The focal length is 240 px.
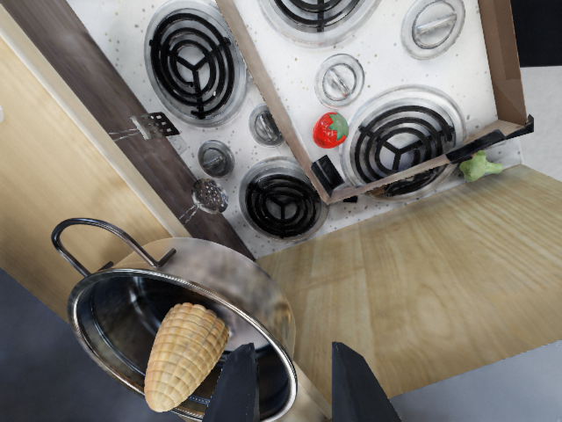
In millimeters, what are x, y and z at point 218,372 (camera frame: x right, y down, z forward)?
(-35, 91, 136)

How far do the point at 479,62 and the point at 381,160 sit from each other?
126 millimetres

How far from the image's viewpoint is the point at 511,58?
0.694 ft

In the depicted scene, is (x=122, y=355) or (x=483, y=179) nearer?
(x=122, y=355)

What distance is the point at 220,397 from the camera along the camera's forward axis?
7.7cm

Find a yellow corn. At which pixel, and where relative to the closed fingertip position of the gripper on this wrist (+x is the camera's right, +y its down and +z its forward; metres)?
(188, 360), offset (-0.046, 0.001, 0.004)

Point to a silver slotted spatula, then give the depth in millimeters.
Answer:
(140, 122), 237 millimeters

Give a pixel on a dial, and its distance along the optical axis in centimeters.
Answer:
(438, 25), 21.9 centimeters

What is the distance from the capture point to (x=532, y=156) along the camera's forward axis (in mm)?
785

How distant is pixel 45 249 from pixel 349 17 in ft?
1.014

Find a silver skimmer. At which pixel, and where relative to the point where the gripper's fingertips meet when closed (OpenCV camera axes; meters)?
(215, 208), offset (-0.082, -0.066, 0.182)

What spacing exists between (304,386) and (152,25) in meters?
0.375

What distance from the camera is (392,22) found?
0.785 feet

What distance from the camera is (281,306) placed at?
0.095m

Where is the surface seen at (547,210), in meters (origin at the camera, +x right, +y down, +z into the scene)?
(0.230, 0.000, 0.208)

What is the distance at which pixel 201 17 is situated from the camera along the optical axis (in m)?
0.264

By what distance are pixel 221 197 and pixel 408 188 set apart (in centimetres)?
22.9

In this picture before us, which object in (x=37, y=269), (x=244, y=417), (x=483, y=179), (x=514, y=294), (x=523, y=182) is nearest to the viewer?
(x=244, y=417)

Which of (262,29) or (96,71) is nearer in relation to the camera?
(262,29)

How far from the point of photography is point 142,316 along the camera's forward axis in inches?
5.23

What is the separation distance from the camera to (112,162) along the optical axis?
97 mm

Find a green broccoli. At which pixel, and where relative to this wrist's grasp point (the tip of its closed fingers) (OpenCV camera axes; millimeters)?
[478,168], offset (212, -111, 165)
